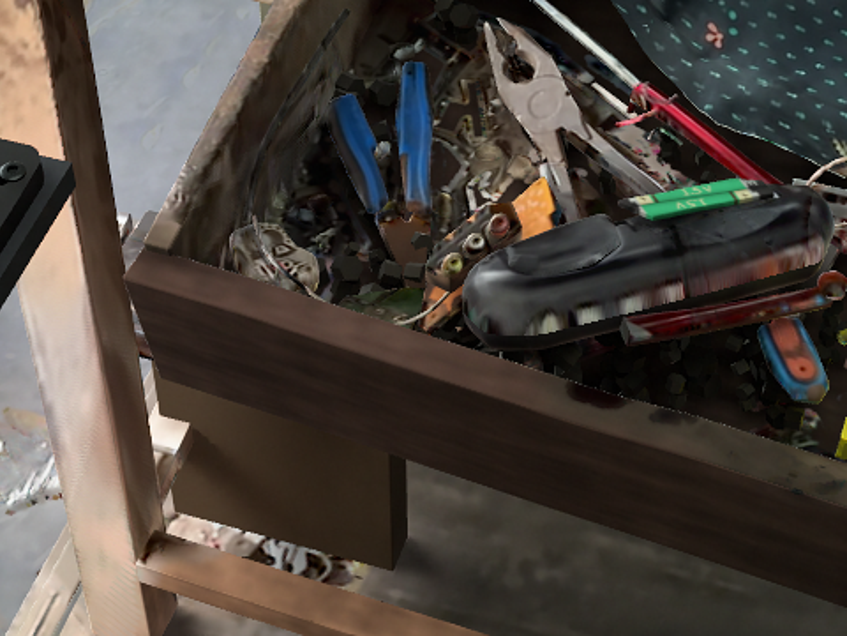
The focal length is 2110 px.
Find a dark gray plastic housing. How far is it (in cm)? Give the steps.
Location: (743, 249)
Edges: (462, 305), (830, 211)
Apparent size = sqrt((830 - 462)**2 + (305 - 211)**2) = 380 px
True size ~ 16.4 cm
Distance = focal length * true size / apparent size = 2110 * 16.4 / 380 = 91.1 cm
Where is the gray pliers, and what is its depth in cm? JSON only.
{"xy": [544, 108], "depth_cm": 100.2}
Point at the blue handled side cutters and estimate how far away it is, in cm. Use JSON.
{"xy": [415, 121], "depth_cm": 101.9}
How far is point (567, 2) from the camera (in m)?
1.077
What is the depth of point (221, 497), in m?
1.777
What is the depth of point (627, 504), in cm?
89.8
